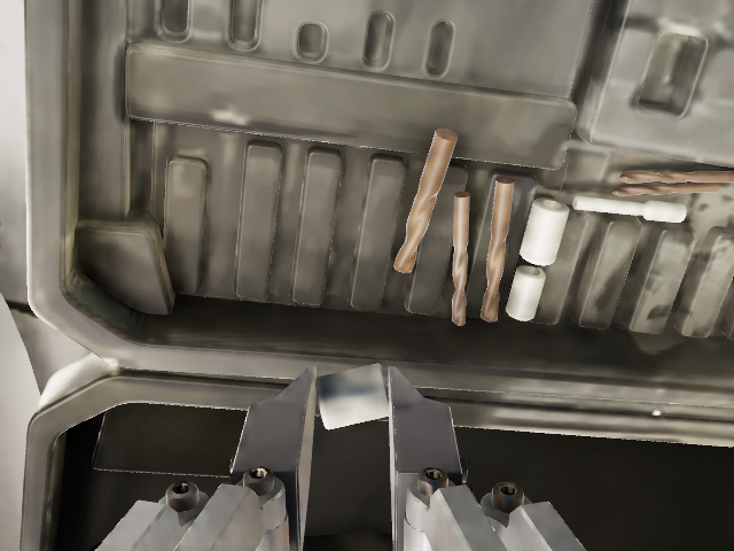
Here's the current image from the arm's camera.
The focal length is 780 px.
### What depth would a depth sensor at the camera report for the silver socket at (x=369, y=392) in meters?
0.196 meters.

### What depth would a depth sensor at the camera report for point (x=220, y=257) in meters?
0.242 meters.

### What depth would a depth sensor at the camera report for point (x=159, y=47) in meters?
0.203 meters.

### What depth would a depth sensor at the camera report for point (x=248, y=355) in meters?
0.230 meters.

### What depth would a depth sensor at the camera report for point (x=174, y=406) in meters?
0.258 meters.

